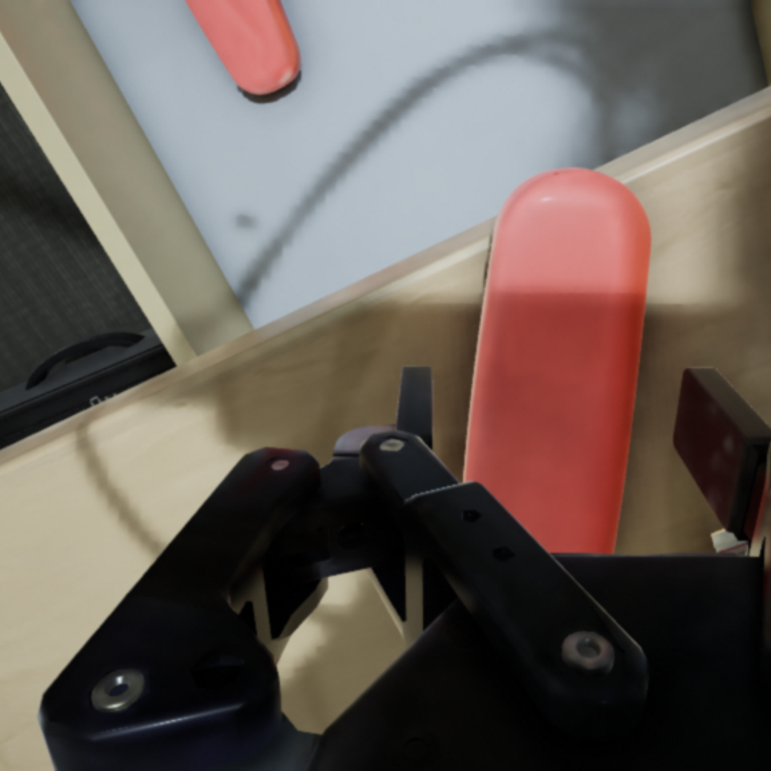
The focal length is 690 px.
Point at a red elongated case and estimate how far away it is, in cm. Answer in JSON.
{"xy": [558, 410], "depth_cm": 17.6}
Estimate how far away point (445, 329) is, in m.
0.188
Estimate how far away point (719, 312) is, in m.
0.185
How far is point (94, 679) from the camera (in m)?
0.073
